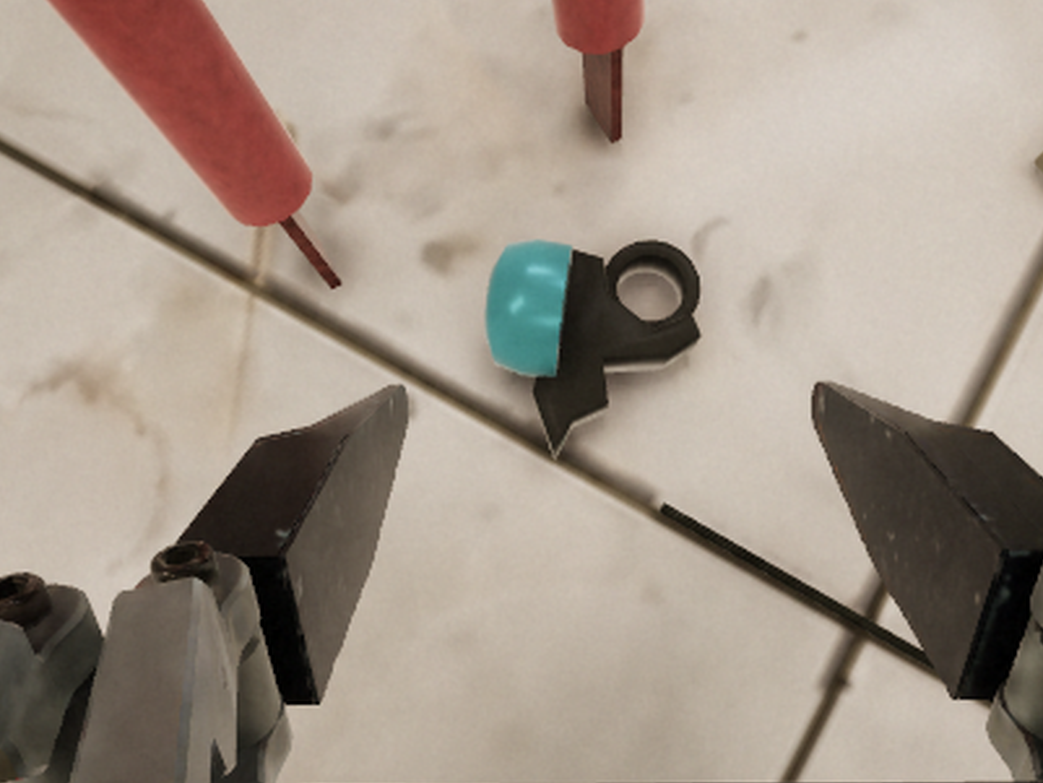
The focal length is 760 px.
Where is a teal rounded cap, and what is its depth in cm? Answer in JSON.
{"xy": [531, 323], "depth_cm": 16.8}
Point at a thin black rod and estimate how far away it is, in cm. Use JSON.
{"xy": [747, 557], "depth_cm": 19.0}
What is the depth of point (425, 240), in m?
0.203
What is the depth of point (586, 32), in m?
0.166
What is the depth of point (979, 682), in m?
0.083
